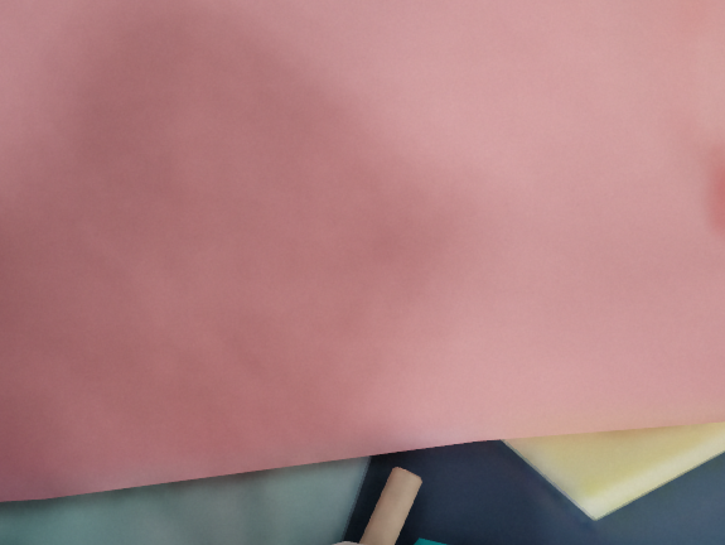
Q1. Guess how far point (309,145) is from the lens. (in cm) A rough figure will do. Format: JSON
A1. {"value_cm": 19}

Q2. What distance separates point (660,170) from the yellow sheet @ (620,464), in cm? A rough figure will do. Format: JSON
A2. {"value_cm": 6}

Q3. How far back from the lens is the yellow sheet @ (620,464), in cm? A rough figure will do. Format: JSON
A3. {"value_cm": 17}

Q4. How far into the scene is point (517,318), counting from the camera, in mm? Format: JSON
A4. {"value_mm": 180}

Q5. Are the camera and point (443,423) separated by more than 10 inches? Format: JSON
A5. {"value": false}

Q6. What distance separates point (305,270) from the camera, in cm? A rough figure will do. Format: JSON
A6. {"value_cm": 18}

